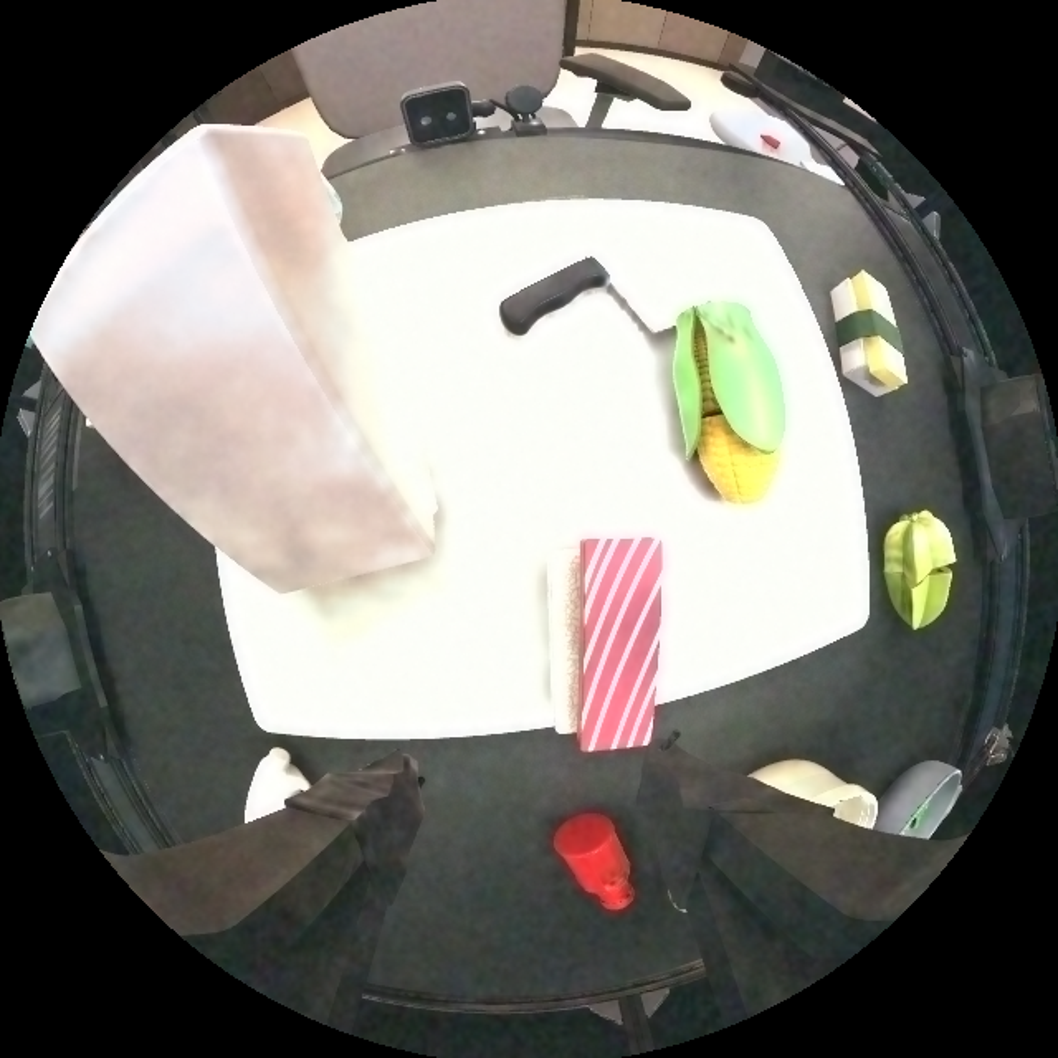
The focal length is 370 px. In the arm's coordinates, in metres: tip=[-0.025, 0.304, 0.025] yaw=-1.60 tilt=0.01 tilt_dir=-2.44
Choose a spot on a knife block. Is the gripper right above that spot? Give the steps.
Knife block: pixel (286, 468)
Going straight down, the gripper lands at: (529, 659)
Offset right in the picture ≈ -0.061 m
Offset up in the picture ≈ 0.067 m
Picture right, in the arm's axes = (cos(yaw), sin(yaw)) = (cos(-1.60), sin(-1.60)) = (-0.029, -1.000)
Picture up, in the arm's axes = (-sin(yaw), cos(yaw)) = (1.000, -0.029)
Move = offset right · picture right + offset up · picture up = -0.061 · (-0.029, -1.000) + 0.067 · (1.000, -0.029) = (0.069, 0.059) m
Target = tip + move = (-0.025, 0.304) + (0.069, 0.059) = (0.044, 0.363) m
Distance to move = √(0.069² + 0.059²) = 0.091 m
Lined up (within 0.02 m)? 0.091 ≥ 0.02, so no
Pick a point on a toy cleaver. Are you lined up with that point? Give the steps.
Toy cleaver: pixel (655, 265)
Going straight down, the gripper lands at: (529, 659)
Offset right in the picture ≈ 0.062 m
Offset up in the picture ≈ 0.184 m
Picture right, in the arm's axes = (cos(yaw), sin(yaw)) = (cos(-1.60), sin(-1.60)) = (-0.029, -1.000)
Picture up, in the arm's axes = (-sin(yaw), cos(yaw)) = (1.000, -0.029)
Move = offset right · picture right + offset up · picture up = 0.062 · (-0.029, -1.000) + 0.184 · (1.000, -0.029) = (0.182, -0.067) m
Target = tip + move = (-0.025, 0.304) + (0.182, -0.067) = (0.157, 0.237) m
Distance to move = √(0.182² + (-0.067)²) = 0.194 m
Lined up (within 0.02 m)? 0.194 ≥ 0.02, so no
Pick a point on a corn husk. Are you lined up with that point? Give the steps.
Corn husk: pixel (759, 407)
Going straight down, the gripper lands at: (529, 659)
Offset right in the picture ≈ 0.078 m
Offset up in the picture ≈ 0.095 m
Picture right, in the arm's axes = (cos(yaw), sin(yaw)) = (cos(-1.60), sin(-1.60)) = (-0.029, -1.000)
Picture up, in the arm's axes = (-sin(yaw), cos(yaw)) = (1.000, -0.029)
Move = offset right · picture right + offset up · picture up = 0.078 · (-0.029, -1.000) + 0.095 · (1.000, -0.029) = (0.093, -0.081) m
Target = tip + move = (-0.025, 0.304) + (0.093, -0.081) = (0.068, 0.223) m
Distance to move = √(0.093² + (-0.081)²) = 0.123 m
Lined up (within 0.02 m)? 0.123 ≥ 0.02, so no
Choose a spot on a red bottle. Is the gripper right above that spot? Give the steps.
Red bottle: pixel (576, 842)
Going straight down, the gripper lands at: (529, 659)
Offset right in the picture ≈ 0.023 m
Offset up in the picture ≈ -0.094 m
Picture right, in the arm's axes = (cos(yaw), sin(yaw)) = (cos(-1.60), sin(-1.60)) = (-0.029, -1.000)
Picture up, in the arm's axes = (-sin(yaw), cos(yaw)) = (1.000, -0.029)
Move = offset right · picture right + offset up · picture up = 0.023 · (-0.029, -1.000) + (-0.094) · (1.000, -0.029) = (-0.095, -0.020) m
Target = tip + move = (-0.025, 0.304) + (-0.095, -0.020) = (-0.120, 0.284) m
Distance to move = √((-0.095)² + (-0.020)²) = 0.097 m
Lined up (within 0.02 m)? 0.097 ≥ 0.02, so no
